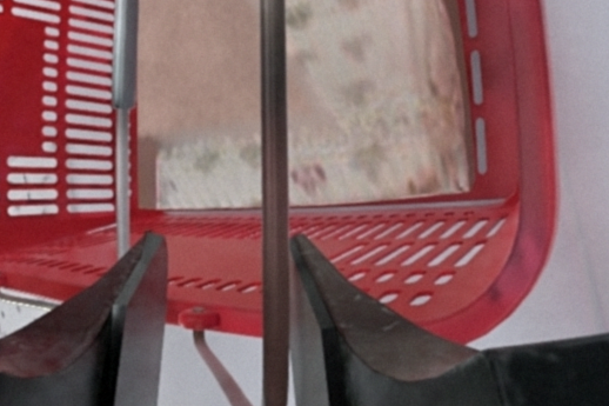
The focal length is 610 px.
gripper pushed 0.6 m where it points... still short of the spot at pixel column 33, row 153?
nope
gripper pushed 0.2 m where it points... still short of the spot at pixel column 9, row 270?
nope
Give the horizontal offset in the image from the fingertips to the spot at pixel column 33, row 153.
186 mm to the left
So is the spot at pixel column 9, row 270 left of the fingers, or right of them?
left
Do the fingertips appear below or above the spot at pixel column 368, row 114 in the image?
below
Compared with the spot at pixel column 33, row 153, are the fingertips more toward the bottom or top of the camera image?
bottom
